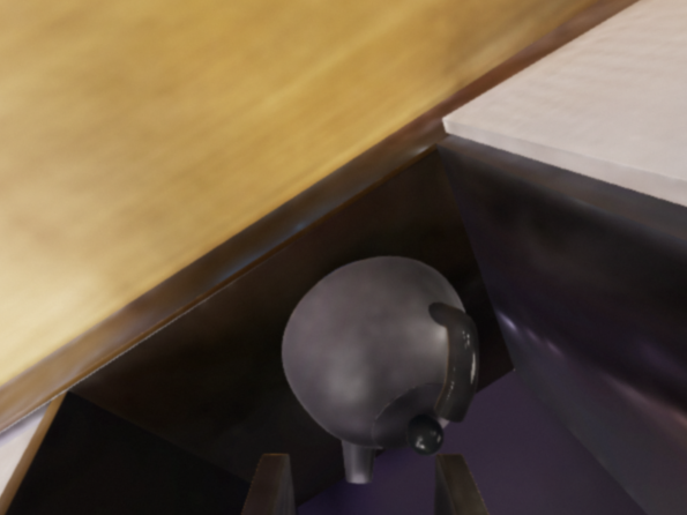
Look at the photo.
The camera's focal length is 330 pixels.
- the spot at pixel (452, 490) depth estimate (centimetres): 7.5
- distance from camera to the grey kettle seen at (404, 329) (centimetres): 17.1
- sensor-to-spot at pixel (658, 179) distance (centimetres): 10.0
